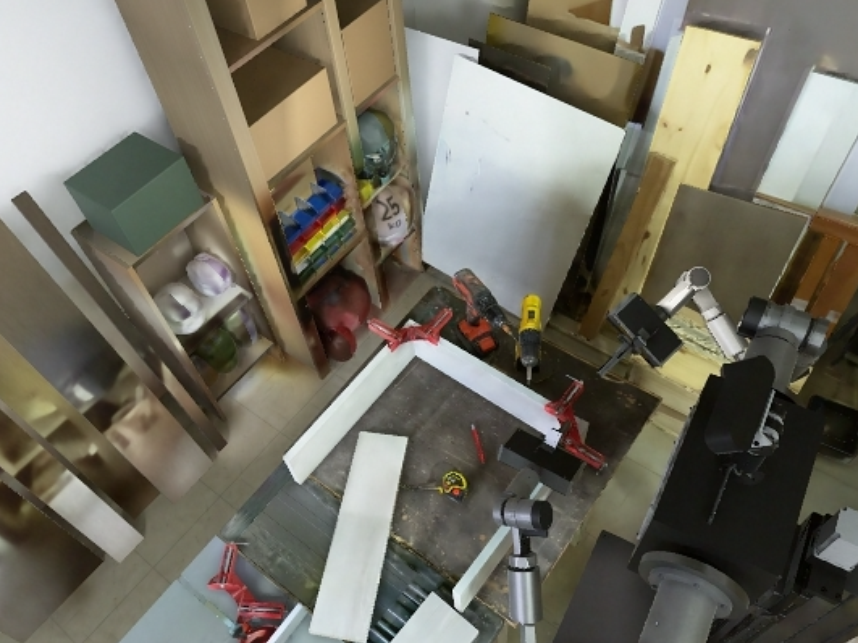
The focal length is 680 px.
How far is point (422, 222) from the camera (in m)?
2.95
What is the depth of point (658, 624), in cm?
97.4
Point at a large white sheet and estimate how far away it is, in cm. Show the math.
Location: (500, 130)
Edge pixels: (435, 164), (586, 228)
Apparent size = √((586 − 435)² + (228 − 164)²) = 164 px
Real size ≈ 65.8 cm
Distance = focal length × real size ÷ apparent size = 680 × 65.8 ÷ 164 = 272.8 cm
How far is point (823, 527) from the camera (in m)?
1.07
